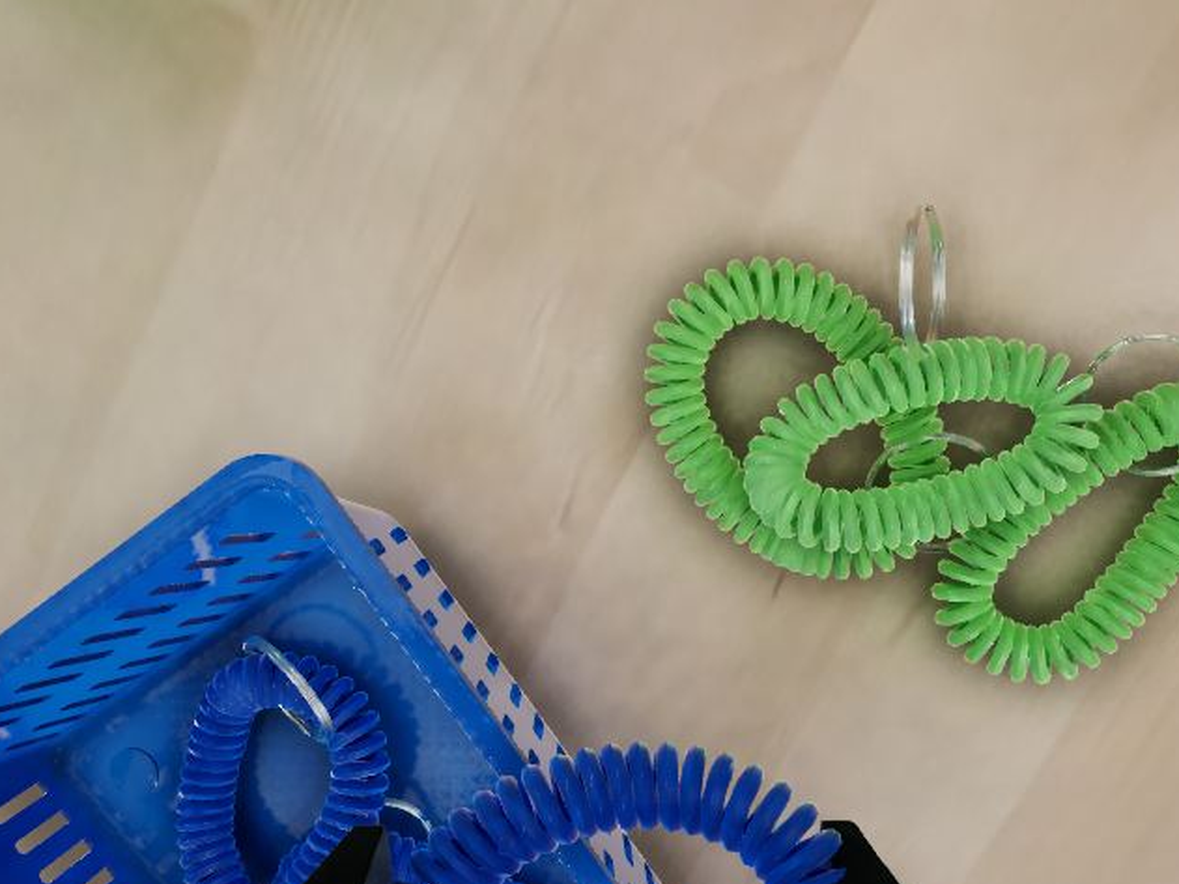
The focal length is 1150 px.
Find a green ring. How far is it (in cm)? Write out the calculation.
Location: (778, 451)
Edge pixels: (850, 366), (1039, 504)
Size in pixels = √((1039 − 850)² + (504 − 366)²) = 234 px
Actual size ≈ 3.8 cm
Distance from the camera = focal length × actual size ÷ size in pixels = 1150 × 3.8 ÷ 234 = 18.7 cm
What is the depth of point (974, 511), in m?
0.191
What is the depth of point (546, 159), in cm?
20.6
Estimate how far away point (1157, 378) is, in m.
0.204
